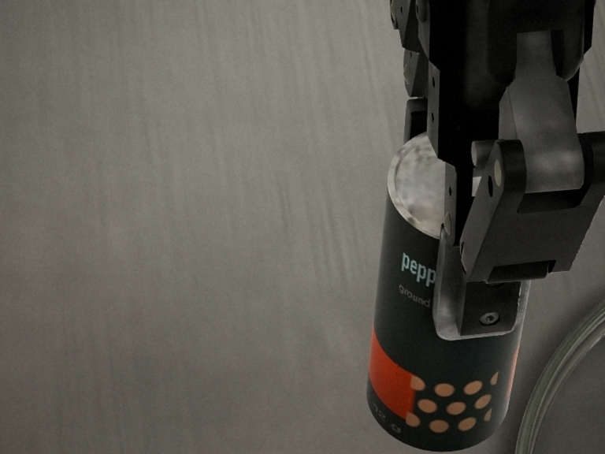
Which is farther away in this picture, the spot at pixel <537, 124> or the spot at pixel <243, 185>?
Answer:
The spot at pixel <243, 185>
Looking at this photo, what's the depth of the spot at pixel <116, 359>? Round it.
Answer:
0.77 m
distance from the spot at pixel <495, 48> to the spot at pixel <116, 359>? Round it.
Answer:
0.33 m
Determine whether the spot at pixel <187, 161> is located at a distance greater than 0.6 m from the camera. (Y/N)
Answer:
Y
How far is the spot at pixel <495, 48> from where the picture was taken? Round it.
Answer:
0.48 m
